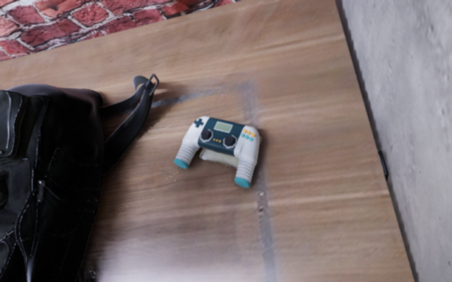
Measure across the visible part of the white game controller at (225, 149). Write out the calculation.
Real size ≈ 15.0 cm
Endpoints: (184, 137), (257, 159)
Size in pixels = √((257 - 184)² + (159 - 137)²) = 76 px
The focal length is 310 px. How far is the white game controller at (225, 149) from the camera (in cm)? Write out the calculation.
Depth = focal length · real size / size in pixels = 310 · 15.0 / 76 = 61.2 cm
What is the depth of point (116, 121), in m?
0.724
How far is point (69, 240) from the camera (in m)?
0.551
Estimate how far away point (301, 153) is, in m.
0.572
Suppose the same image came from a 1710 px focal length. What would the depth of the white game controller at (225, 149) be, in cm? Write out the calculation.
Depth = focal length · real size / size in pixels = 1710 · 15.0 / 76 = 337.5 cm
